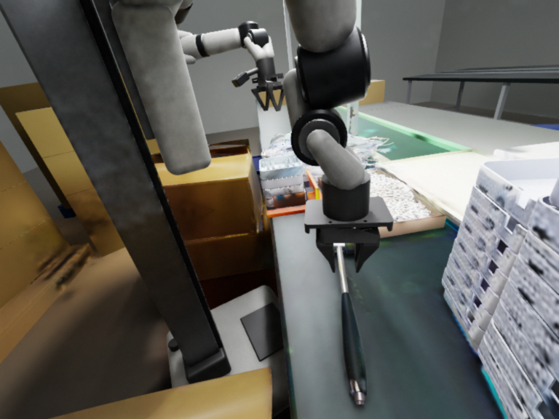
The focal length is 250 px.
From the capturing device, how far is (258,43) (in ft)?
2.379

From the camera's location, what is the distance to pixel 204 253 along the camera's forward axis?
1106 millimetres

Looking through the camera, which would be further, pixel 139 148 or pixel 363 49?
pixel 139 148

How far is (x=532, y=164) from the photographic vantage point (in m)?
0.258

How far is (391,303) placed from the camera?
0.357 metres

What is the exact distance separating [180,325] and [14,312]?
132.4 cm

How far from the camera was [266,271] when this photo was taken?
47.72 inches

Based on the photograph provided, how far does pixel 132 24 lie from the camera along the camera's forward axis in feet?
1.272

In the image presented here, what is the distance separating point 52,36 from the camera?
37.6 centimetres

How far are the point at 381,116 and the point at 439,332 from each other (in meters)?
1.472

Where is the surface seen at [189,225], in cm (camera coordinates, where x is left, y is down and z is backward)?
(37.8, 6.6, -104.0)

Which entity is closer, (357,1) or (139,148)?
(139,148)

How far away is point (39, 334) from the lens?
4.307 ft

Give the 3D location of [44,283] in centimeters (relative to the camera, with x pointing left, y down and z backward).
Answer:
(143.8, 45.1, -151.2)

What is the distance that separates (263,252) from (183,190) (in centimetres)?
43.9

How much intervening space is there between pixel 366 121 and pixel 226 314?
51.38 inches

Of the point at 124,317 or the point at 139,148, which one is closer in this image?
the point at 139,148

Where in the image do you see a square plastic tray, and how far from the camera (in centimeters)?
(266,166), 68.5 centimeters
